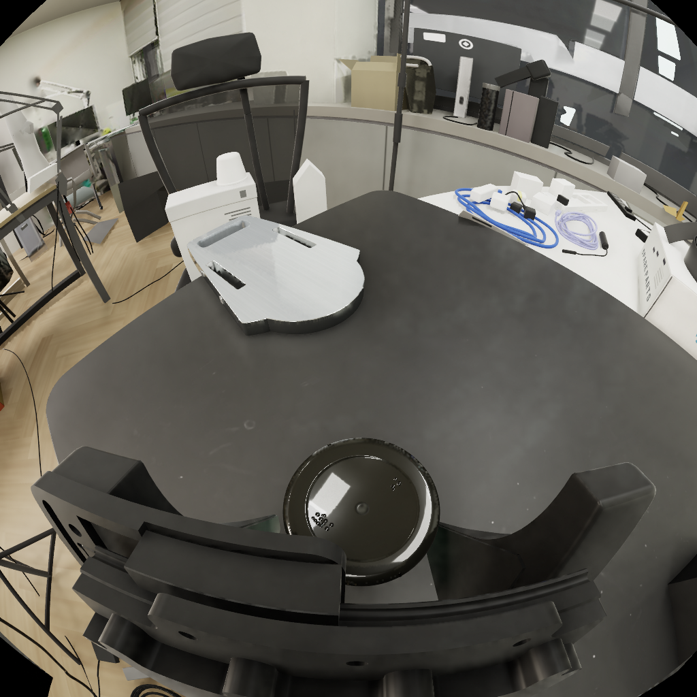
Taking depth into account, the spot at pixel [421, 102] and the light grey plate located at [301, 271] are 144 cm apart.
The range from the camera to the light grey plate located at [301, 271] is 37 cm.
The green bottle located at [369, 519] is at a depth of 11 cm.
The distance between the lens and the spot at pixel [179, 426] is 26 cm.
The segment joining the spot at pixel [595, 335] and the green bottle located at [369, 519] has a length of 39 cm.
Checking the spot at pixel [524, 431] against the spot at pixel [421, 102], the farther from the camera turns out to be the spot at pixel [421, 102].
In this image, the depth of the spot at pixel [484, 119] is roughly 106 cm.
